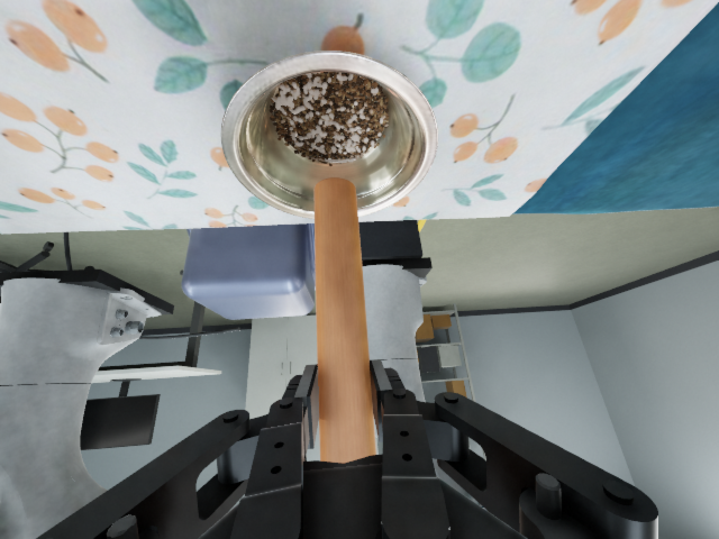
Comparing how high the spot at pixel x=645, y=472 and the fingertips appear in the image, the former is lower.
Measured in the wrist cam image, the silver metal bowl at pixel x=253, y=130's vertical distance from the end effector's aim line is 0.145 m up.
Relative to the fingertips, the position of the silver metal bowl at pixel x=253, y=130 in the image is higher.
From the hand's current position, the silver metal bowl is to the left.
